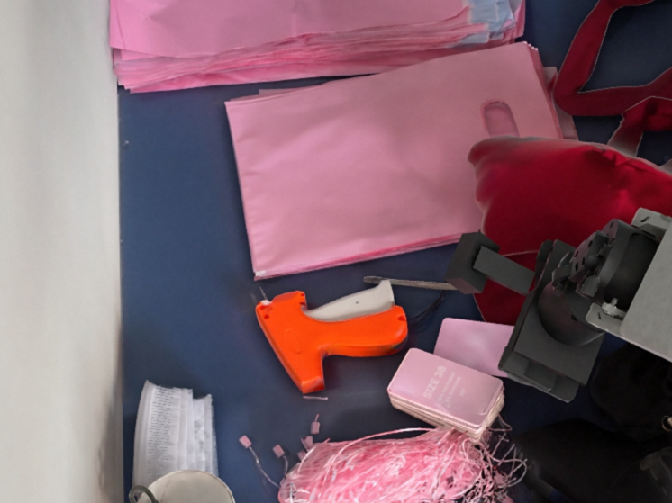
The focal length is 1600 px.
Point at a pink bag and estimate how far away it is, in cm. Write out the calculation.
Location: (398, 157)
Edge pixels: (239, 187), (553, 124)
Size in pixels = sqrt((553 - 239)^2 + (187 - 124)^2) = 320 px
Actual size ≈ 30.3 cm
Depth = focal length * actual size / size in pixels = 1600 * 30.3 / 320 = 151.5 cm
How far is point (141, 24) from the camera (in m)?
1.599
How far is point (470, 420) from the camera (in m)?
1.318
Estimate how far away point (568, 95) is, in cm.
154.1
